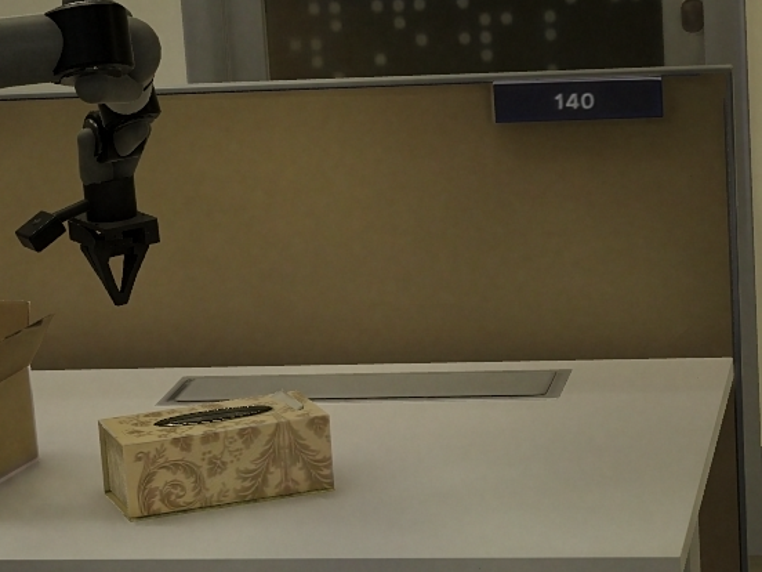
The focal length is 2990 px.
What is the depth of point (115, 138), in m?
3.21
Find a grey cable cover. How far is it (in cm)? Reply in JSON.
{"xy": [182, 382], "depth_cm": 379.4}
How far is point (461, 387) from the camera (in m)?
3.67
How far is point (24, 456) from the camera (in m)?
3.44
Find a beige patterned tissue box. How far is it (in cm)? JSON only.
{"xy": [217, 473], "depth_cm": 323.2}
